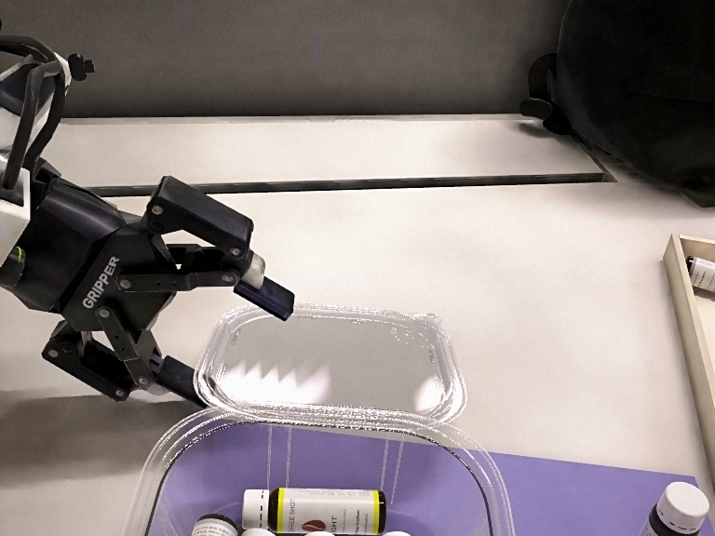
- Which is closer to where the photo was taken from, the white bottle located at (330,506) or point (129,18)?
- The white bottle located at (330,506) is closest.
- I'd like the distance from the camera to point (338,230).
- Estimated at 677 mm.
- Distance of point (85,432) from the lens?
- Close to 468 mm.
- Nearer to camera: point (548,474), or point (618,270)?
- Point (548,474) is the nearer one.
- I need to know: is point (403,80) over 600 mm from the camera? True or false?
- true
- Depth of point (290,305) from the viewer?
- It's 442 mm away.
